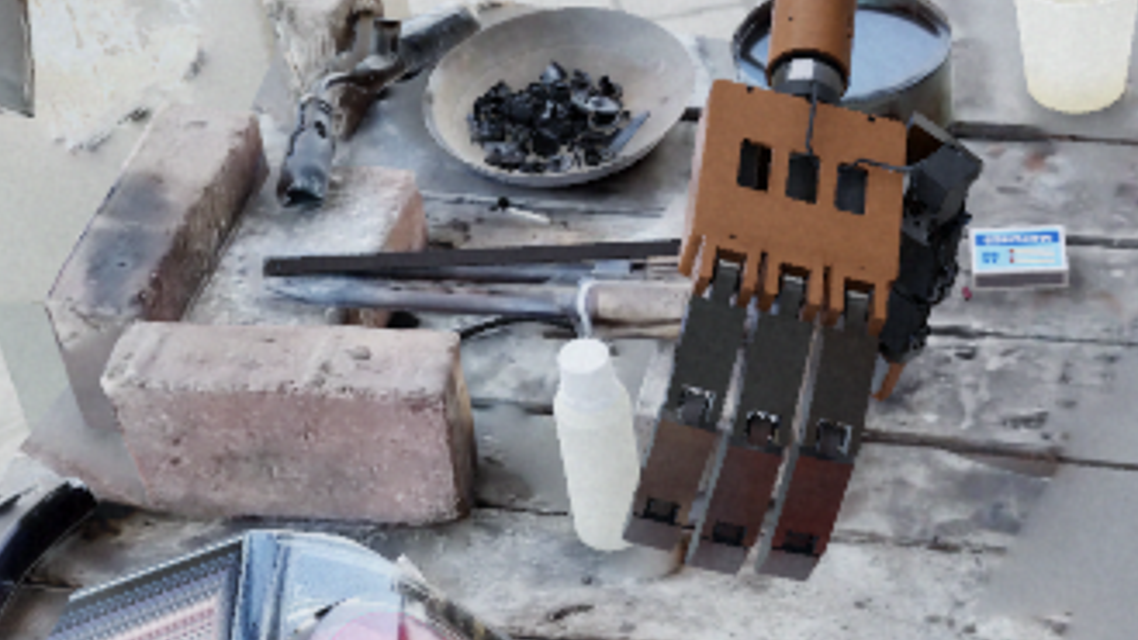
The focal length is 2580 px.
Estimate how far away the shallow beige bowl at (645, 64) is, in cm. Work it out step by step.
Actual span ≈ 20.3 cm
Edge pixels: (421, 96), (690, 96)
Span in pixels = 690 - 421 = 269 px
Distance from the camera = focal length × actual span / span in pixels = 2580 × 20.3 / 269 = 194.7 cm
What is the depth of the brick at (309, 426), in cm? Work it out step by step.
Actual span ≈ 22.2 cm
Edge pixels: (118, 422), (473, 430)
Span in pixels = √((473 - 118)² + (430 - 422)²) = 355 px
Distance from the camera = focal length × actual span / span in pixels = 2580 × 22.2 / 355 = 161.3 cm
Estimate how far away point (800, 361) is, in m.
1.383
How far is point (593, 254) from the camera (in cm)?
168.2
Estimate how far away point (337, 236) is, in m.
1.774
